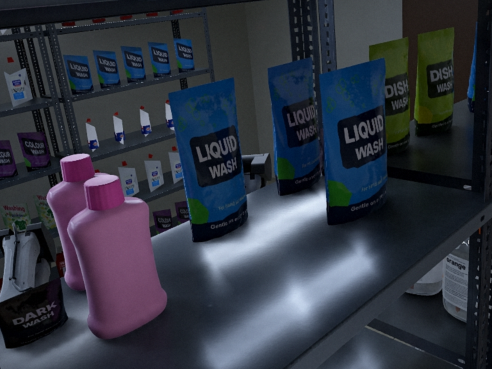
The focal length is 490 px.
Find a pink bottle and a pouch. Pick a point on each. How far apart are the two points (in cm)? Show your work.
Pink bottle: at (107, 250), depth ≈ 53.3 cm
Pouch: at (296, 84), depth ≈ 90.6 cm
Difference across the image ≈ 36.7 cm
Depth difference = 90.6 - 53.3 = 37.3 cm
Total distance = √(difference across the image² + depth difference²) = √(36.7² + 37.3²) = 52.3 cm
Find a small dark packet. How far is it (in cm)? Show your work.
Location: (19, 325)
Edge pixels: (24, 292), (43, 336)
Size in the image = √((43 - 24)² + (336 - 292)²) = 48 px
Real size ≈ 5.7 cm
Depth = focal length · real size / size in the image = 490 · 5.7 / 48 = 58.2 cm
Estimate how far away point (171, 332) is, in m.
0.564
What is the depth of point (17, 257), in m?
0.939
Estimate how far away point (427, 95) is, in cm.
115.1
